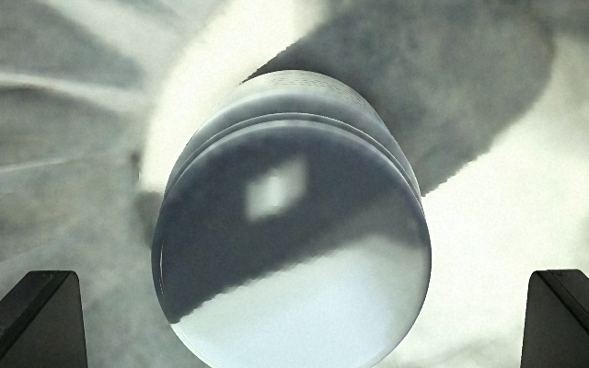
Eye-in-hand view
<question>Which of the spot at [370, 175] or the spot at [249, 77] is the shorter distance from the camera? Return JSON.</question>
<answer>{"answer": "spot at [370, 175]"}</answer>
<question>Length of the straight line joining the spot at [166, 236] and the spot at [370, 175]? Measure in cm. No need to be exact. Return JSON.</question>
<answer>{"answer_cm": 3}</answer>
<question>How far away does the spot at [428, 11] sit from the point where this was shot? Measure in cm. No need to be exact. Return JSON.</question>
<answer>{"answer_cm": 16}</answer>
<question>Distance from the spot at [329, 364] to the spot at [249, 77]? Measure in cm. No need to be exact. Return JSON.</question>
<answer>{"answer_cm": 8}</answer>
